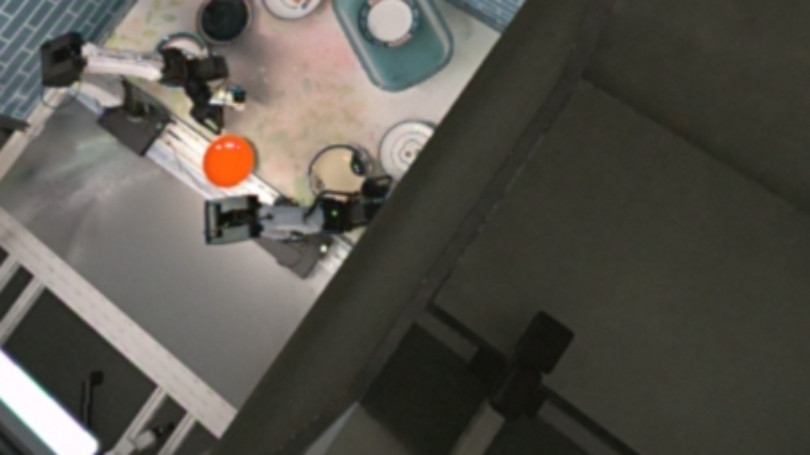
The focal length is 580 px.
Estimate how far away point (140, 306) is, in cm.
161.7
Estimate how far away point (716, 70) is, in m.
1.161
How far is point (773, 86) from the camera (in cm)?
108.6
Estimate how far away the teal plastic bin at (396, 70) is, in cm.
157.8
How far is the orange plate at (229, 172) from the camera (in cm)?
167.4
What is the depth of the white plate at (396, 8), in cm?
169.2
